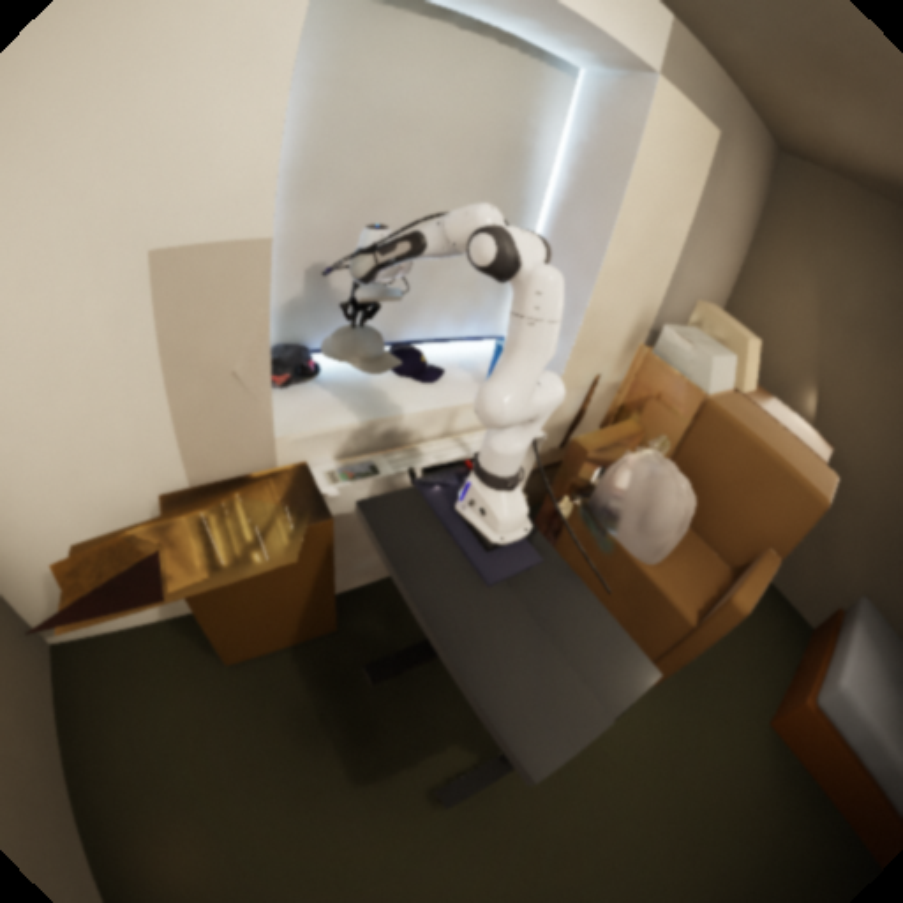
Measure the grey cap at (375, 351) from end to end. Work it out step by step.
Physical size ≈ 24.3 cm
Edges: (331, 334), (401, 362)
Apparent size = √((401 − 331)² + (362 − 334)²) = 75 px
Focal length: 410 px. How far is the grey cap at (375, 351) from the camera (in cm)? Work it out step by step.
Depth = focal length × physical size ÷ apparent size = 410 × 24.3 ÷ 75 = 132.8 cm
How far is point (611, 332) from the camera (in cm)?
176.0
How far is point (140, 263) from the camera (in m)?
0.67
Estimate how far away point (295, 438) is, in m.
1.23
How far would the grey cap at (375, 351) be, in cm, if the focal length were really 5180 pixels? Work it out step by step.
Depth = focal length × physical size ÷ apparent size = 5180 × 24.3 ÷ 75 = 1678.3 cm
